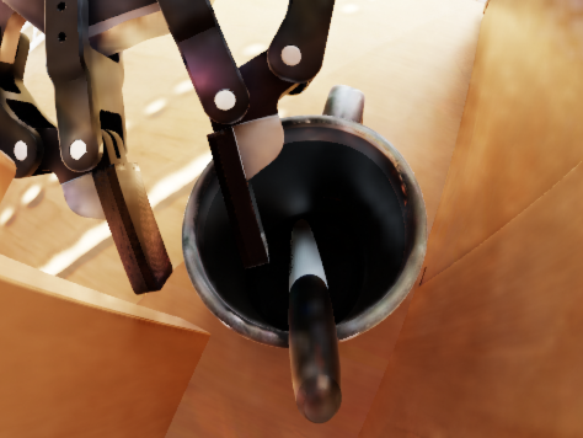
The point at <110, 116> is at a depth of 10.7 centimeters.
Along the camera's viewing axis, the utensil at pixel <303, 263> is 11.9 centimeters out.
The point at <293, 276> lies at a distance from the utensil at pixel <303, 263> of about 0.6 centimeters.
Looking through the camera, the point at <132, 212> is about 9.6 centimeters away.
